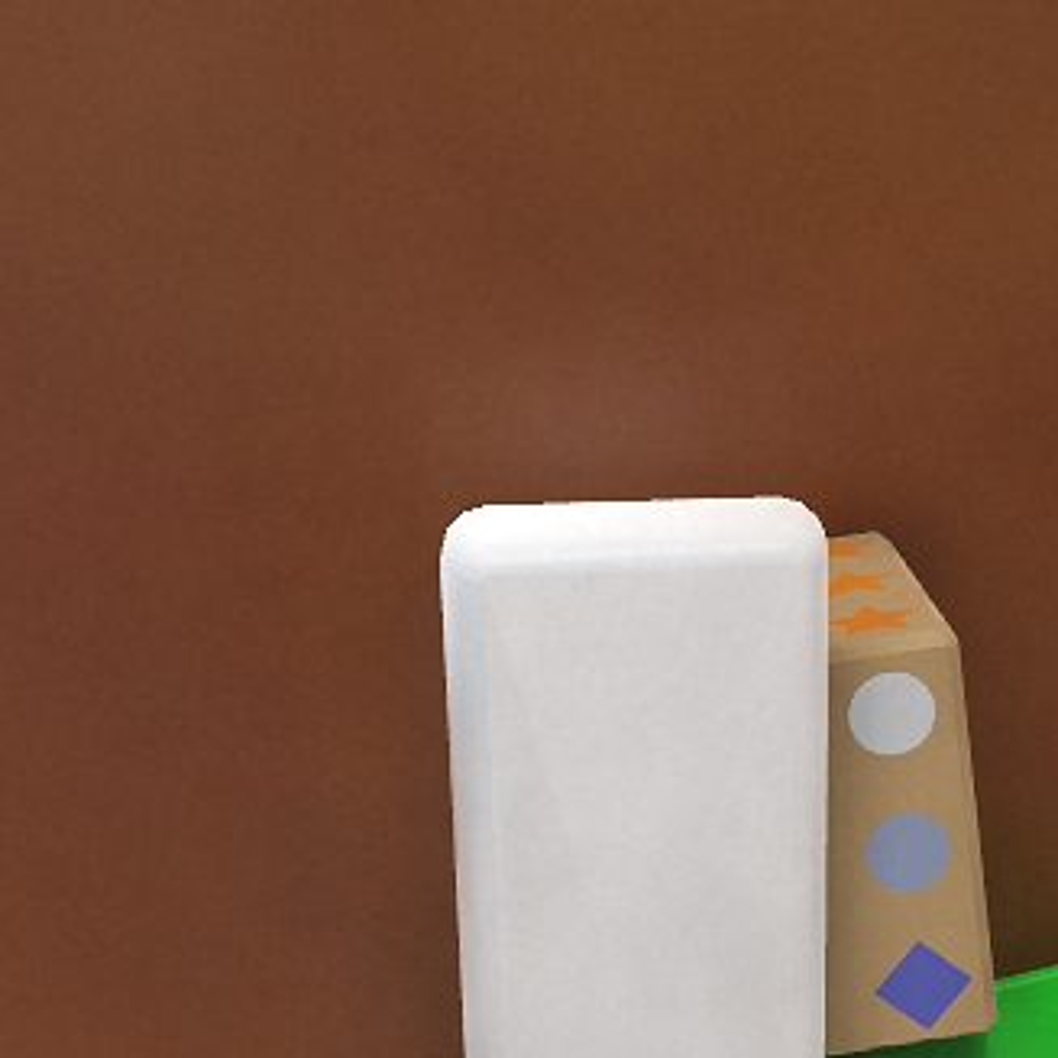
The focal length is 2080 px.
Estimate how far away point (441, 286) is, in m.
0.28
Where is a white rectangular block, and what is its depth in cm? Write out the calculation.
Pixel: (684, 800)
Opposite edges: (459, 947), (825, 947)
Apparent size = 825 − 459 = 366 px
Real size ≈ 4.2 cm
Distance = focal length × real size / apparent size = 2080 × 4.2 / 366 = 23.9 cm
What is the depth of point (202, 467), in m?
0.28
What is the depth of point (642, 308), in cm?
28.0
